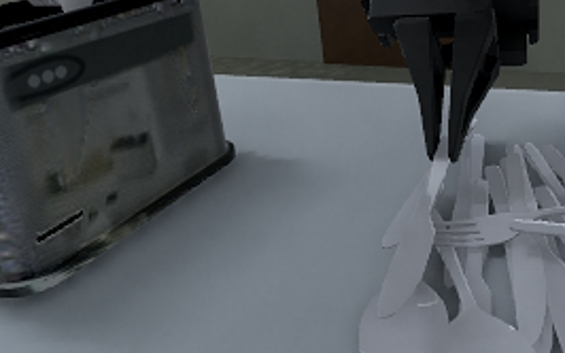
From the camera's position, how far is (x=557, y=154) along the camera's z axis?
0.363 metres

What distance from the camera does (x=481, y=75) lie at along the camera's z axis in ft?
1.134

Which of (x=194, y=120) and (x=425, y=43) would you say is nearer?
(x=425, y=43)

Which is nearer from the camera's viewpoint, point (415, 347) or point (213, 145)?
point (415, 347)

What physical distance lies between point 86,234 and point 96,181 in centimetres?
2.9

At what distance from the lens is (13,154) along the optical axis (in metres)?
0.302

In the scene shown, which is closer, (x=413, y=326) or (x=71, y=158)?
(x=413, y=326)

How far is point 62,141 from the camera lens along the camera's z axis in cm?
32.2

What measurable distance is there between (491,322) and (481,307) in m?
0.014

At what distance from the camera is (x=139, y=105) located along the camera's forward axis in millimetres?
361

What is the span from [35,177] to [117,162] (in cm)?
5.1

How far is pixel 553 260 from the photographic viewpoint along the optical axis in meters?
0.270

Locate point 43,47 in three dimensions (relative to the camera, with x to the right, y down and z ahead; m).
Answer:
(-0.118, -0.065, 0.304)

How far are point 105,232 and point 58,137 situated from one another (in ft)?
0.213

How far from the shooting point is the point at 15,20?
371 millimetres

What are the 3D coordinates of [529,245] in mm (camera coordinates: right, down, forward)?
(120, 34, 280)

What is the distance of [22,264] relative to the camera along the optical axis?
1.053ft
